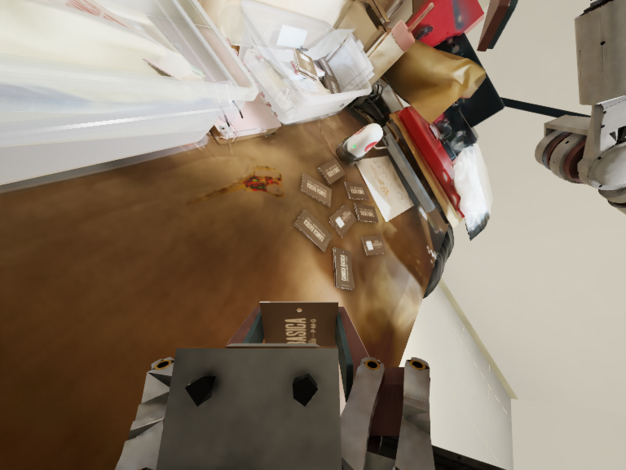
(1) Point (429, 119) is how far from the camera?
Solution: 69.0 cm.
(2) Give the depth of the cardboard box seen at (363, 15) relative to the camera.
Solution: 62.3 cm.
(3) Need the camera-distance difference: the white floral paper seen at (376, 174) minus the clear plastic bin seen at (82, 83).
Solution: 59.1 cm.
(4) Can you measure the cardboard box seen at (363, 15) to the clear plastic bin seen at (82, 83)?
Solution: 73.9 cm.
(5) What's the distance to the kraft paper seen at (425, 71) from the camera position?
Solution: 71.9 cm.
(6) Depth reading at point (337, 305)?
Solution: 14.5 cm.
